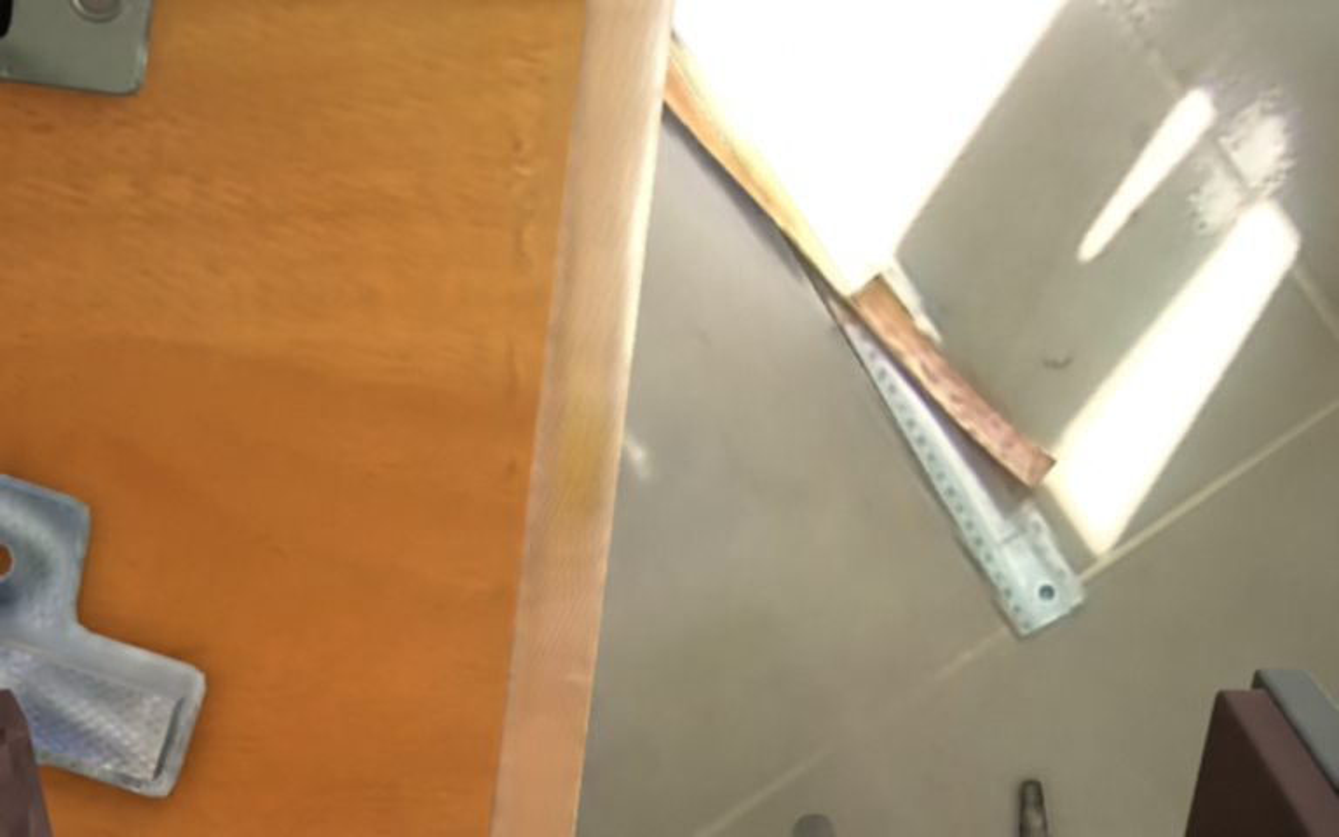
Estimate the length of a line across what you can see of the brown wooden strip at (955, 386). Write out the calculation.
Actual span ≈ 13.5 cm
Opposite edges: (862, 286), (1042, 480)
Span in the image = √((1042 − 862)² + (480 − 286)²) = 265 px
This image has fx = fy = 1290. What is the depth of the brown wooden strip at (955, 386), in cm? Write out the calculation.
Depth = focal length × actual span / span in the image = 1290 × 13.5 / 265 = 65.7 cm
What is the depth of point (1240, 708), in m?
0.085
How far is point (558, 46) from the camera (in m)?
0.183
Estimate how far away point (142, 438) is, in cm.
18.6
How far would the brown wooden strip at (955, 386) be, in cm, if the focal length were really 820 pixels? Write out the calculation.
Depth = focal length × actual span / span in the image = 820 × 13.5 / 265 = 41.8 cm
